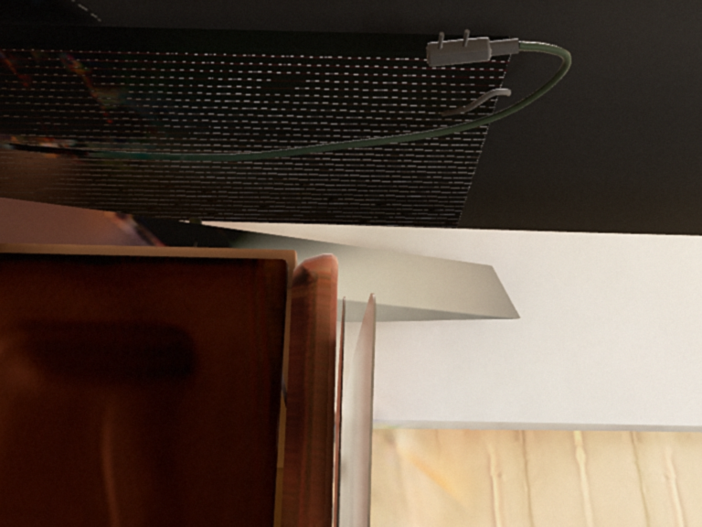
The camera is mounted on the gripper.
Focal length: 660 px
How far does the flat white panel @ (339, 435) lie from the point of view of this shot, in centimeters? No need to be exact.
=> approx. 28 cm
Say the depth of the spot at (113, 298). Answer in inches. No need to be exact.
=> approx. 12 in
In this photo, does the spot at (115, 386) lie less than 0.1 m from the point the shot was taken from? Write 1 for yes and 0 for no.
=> 0
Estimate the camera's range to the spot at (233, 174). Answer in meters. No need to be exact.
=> approx. 0.87 m
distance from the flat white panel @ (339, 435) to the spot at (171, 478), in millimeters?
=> approx. 69 mm
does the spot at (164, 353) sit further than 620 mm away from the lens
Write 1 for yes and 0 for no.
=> 0
